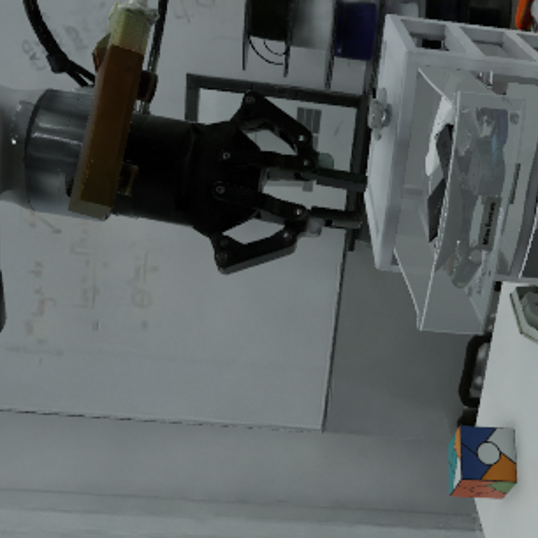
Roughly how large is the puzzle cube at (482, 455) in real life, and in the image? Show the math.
Physical span ≈ 7.4 cm
Endpoints: (482, 427), (482, 497)
Span in pixels = 497 − 427 = 70 px
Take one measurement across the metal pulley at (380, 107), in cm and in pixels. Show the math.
Physical span ≈ 4.2 cm
Endpoints: (376, 140), (383, 88)
Span in pixels = √((383 − 376)² + (140 − 88)²) = 52 px
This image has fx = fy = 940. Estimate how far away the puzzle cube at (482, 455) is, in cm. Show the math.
Depth = focal length × physical span ÷ span in pixels = 940 × 7.4 ÷ 70 = 99.4 cm
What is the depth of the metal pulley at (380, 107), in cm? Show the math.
Depth = focal length × physical span ÷ span in pixels = 940 × 4.2 ÷ 52 = 75.9 cm
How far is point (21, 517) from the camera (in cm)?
176.4
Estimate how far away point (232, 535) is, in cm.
182.5
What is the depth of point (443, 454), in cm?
211.5
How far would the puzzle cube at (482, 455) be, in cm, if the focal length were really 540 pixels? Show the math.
Depth = focal length × physical span ÷ span in pixels = 540 × 7.4 ÷ 70 = 57.1 cm
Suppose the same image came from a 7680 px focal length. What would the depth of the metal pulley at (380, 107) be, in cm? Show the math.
Depth = focal length × physical span ÷ span in pixels = 7680 × 4.2 ÷ 52 = 620.3 cm
